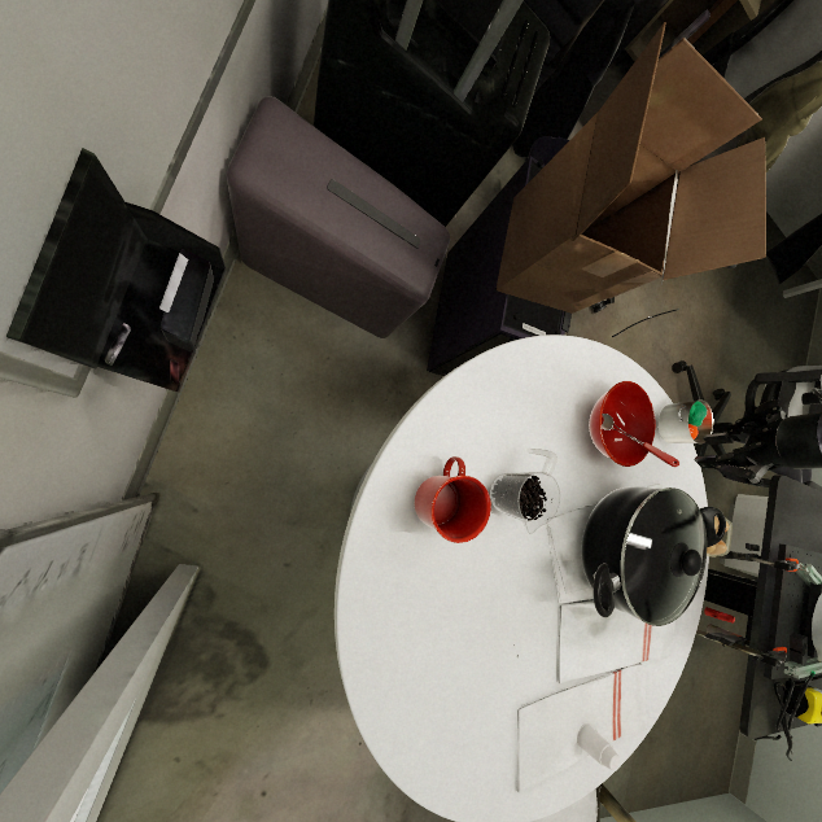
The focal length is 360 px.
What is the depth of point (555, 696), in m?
0.659
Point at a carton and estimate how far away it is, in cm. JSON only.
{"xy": [606, 169], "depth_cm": 55.7}
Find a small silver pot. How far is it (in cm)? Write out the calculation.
Pixel: (673, 415)
Endpoints: (658, 422), (713, 422)
Apparent size = 713 - 658 = 55 px
True size ~ 11.5 cm
Depth = focal length * true size / apparent size = 360 * 11.5 / 55 = 75.3 cm
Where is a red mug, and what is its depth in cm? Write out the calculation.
Pixel: (464, 517)
Endpoints: (430, 477), (480, 533)
Apparent size = sqrt((480 - 430)**2 + (533 - 477)**2) = 75 px
True size ~ 10.9 cm
Depth = focal length * true size / apparent size = 360 * 10.9 / 75 = 52.3 cm
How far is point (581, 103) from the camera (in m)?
1.290
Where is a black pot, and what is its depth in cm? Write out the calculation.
Pixel: (612, 524)
Endpoints: (604, 617), (625, 487)
Apparent size = sqrt((625 - 604)**2 + (617 - 487)**2) = 132 px
True size ~ 23.6 cm
Depth = focal length * true size / apparent size = 360 * 23.6 / 132 = 64.4 cm
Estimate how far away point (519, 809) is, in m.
0.633
